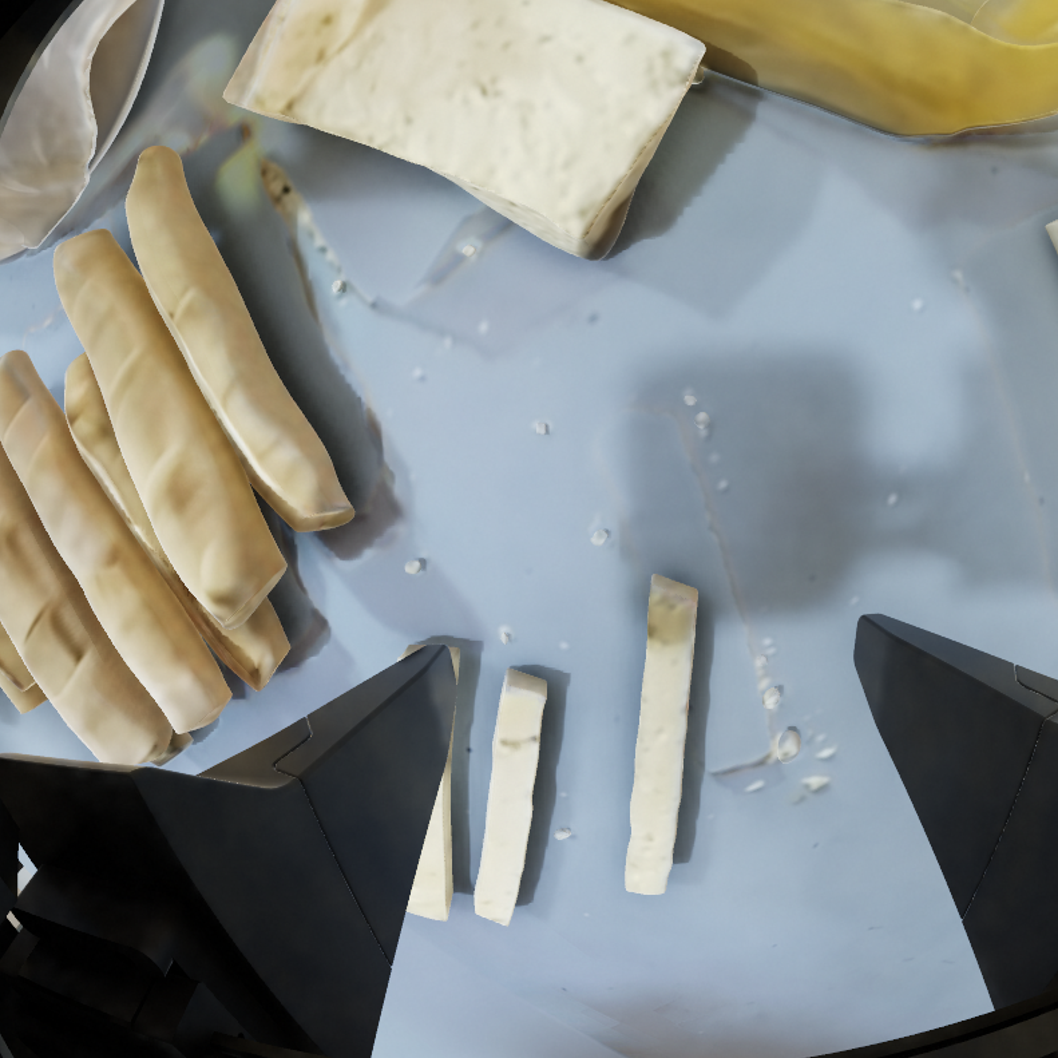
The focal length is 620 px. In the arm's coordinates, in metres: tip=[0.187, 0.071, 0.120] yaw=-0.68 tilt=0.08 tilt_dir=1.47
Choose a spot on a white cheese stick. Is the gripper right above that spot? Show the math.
White cheese stick: pixel (661, 688)
Going straight down, the gripper lands at: (652, 588)
Error right in the image ≈ 0.001 m
Error up in the image ≈ -0.027 m
Image right, in the arm's axes = (cos(yaw), sin(yaw)) = (cos(-0.68), sin(-0.68)) = (0.778, -0.629)
Image up, in the arm's axes = (-sin(yaw), cos(yaw)) = (0.629, 0.778)
Move = error right × image right + error up × image up = 0.001 × (0.778, -0.629) + (-0.027) × (0.629, 0.778) = (-0.016, -0.022) m
Target = tip + move = (0.187, 0.071) + (-0.016, -0.022) = (0.171, 0.049) m
Length of the move = √((-0.016)² + (-0.022)²) = 0.027 m
Lined up (within 0.02 m)? 0.027 ≥ 0.02, so no
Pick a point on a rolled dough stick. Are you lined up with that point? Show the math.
Rolled dough stick: pixel (91, 268)
Going straight down, the gripper lands at: (652, 588)
Error right in the image ≈ -0.132 m
Error up in the image ≈ 0.101 m
Image right, in the arm's axes = (cos(yaw), sin(yaw)) = (cos(-0.68), sin(-0.68)) = (0.778, -0.629)
Image up, in the arm's axes = (-sin(yaw), cos(yaw)) = (0.629, 0.778)
Move = error right × image right + error up × image up = -0.132 × (0.778, -0.629) + 0.101 × (0.629, 0.778) = (-0.039, 0.162) m
Target = tip + move = (0.187, 0.071) + (-0.039, 0.162) = (0.148, 0.233) m
Length of the move = √((-0.039)² + 0.162²) = 0.167 m
Lined up (within 0.02 m)? 0.167 ≥ 0.02, so no
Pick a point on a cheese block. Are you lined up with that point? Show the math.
Cheese block: pixel (561, 141)
Going straight down, the gripper lands at: (652, 588)
Error right in the image ≈ -0.012 m
Error up in the image ≈ 0.099 m
Image right, in the arm's axes = (cos(yaw), sin(yaw)) = (cos(-0.68), sin(-0.68)) = (0.778, -0.629)
Image up, in the arm's axes = (-sin(yaw), cos(yaw)) = (0.629, 0.778)
Move = error right × image right + error up × image up = -0.012 × (0.778, -0.629) + 0.099 × (0.629, 0.778) = (0.053, 0.085) m
Target = tip + move = (0.187, 0.071) + (0.053, 0.085) = (0.240, 0.156) m
Length of the move = √(0.053² + 0.085²) = 0.100 m
Lined up (within 0.02 m)? 0.100 ≥ 0.02, so no
